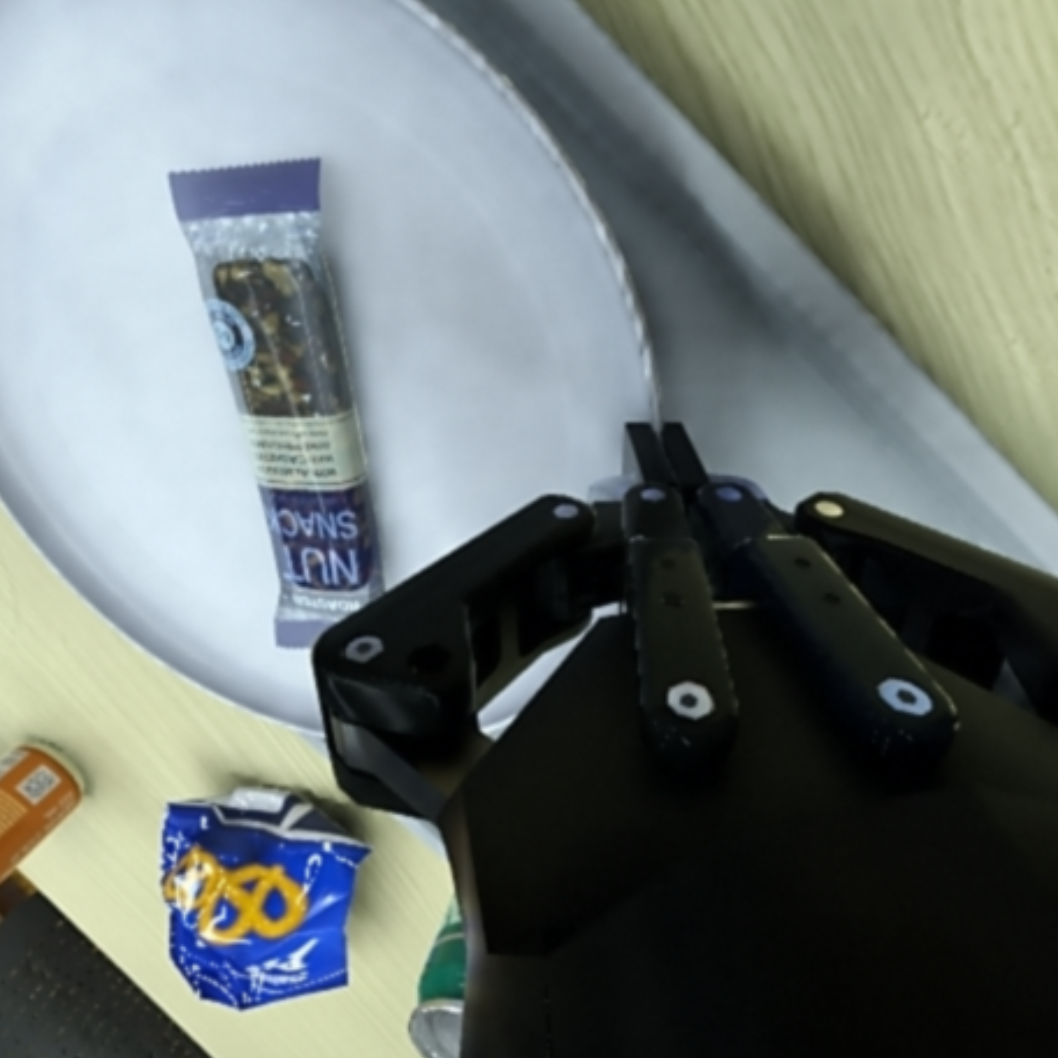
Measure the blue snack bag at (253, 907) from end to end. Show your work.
True span ≈ 12.5 cm
Opposite edges: (235, 1009), (276, 788)
Span in the image = √((276 − 235)² + (1009 − 788)²) = 225 px
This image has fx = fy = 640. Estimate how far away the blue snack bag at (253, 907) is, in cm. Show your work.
Distance from the camera = focal length × true span / span in the image = 640 × 12.5 / 225 = 35.6 cm
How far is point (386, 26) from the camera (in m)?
0.15
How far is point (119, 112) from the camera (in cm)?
18.4
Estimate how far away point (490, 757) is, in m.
0.08
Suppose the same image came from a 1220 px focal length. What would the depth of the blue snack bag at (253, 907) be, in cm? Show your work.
Distance from the camera = focal length × true span / span in the image = 1220 × 12.5 / 225 = 67.8 cm
